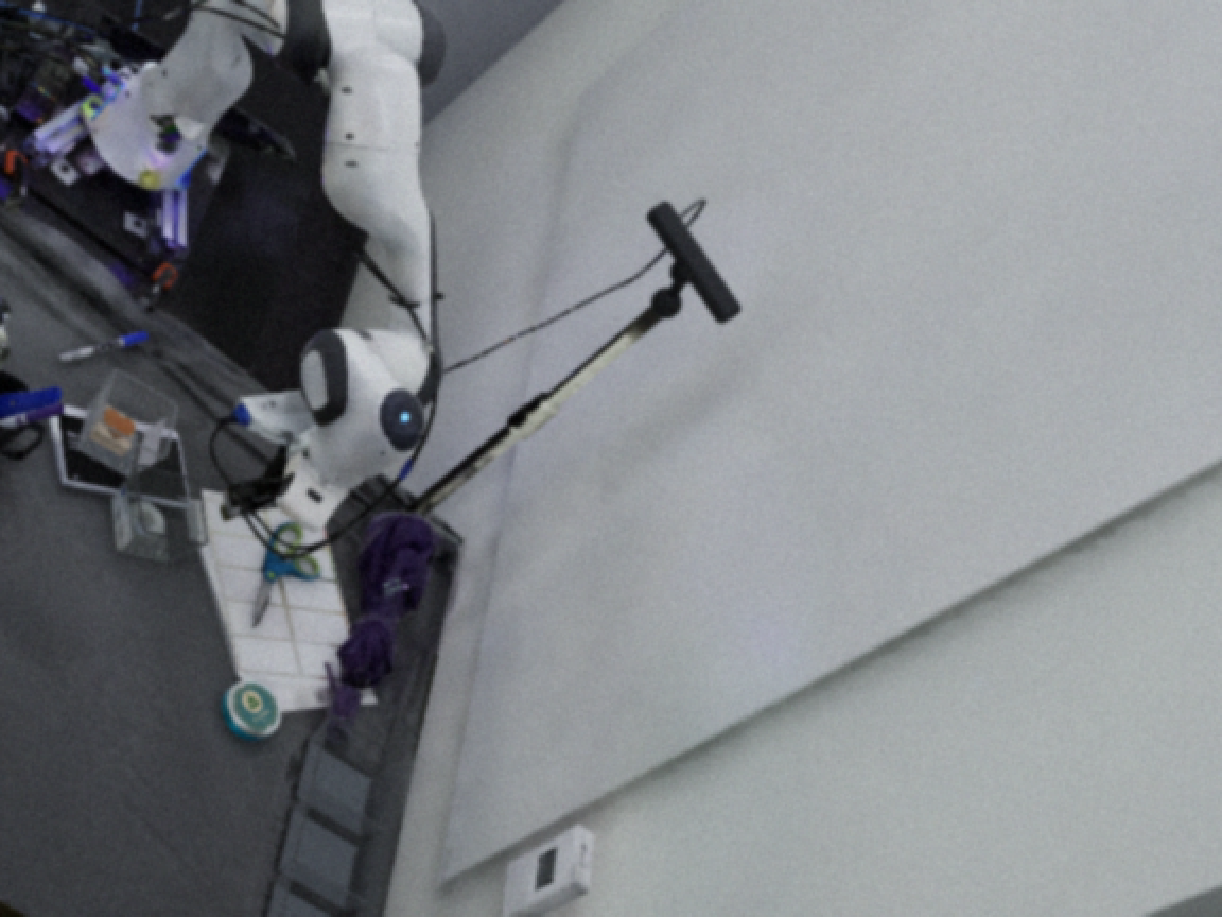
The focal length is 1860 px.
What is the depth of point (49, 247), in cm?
251.1
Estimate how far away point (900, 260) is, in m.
2.285
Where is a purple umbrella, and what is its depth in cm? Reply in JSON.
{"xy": [378, 563], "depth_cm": 260.6}
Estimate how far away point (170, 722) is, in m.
2.271
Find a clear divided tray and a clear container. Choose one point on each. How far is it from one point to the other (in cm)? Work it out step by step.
Clear divided tray: at (321, 875), depth: about 224.5 cm
Clear container: at (147, 485), depth: about 237.8 cm
Difference across the image: about 52.6 cm
Depth difference = 237.8 - 224.5 = 13.3 cm
Total distance = sqrt(difference across the image^2 + depth difference^2) = sqrt(52.6^2 + 13.3^2) = 54.3 cm
